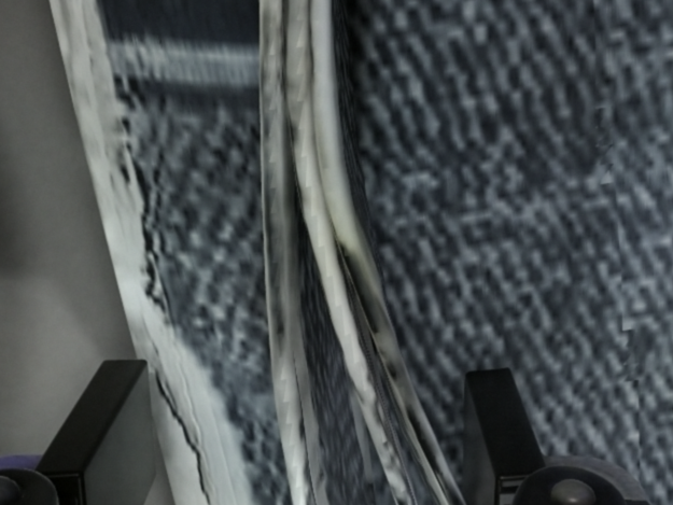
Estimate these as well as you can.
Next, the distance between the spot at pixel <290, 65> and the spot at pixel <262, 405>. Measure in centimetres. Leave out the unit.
6.9
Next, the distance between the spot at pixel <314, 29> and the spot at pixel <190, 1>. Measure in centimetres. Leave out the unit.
3.8
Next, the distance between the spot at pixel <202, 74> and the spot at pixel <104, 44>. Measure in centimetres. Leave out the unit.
1.5
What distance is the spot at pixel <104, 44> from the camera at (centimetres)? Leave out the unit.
13.6
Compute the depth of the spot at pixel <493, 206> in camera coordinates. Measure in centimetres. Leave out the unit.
13.7
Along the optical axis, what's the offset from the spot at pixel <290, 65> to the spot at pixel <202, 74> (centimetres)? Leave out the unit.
3.5
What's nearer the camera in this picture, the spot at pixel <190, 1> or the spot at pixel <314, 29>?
spot at pixel <314, 29>
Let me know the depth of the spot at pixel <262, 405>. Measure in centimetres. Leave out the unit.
15.4
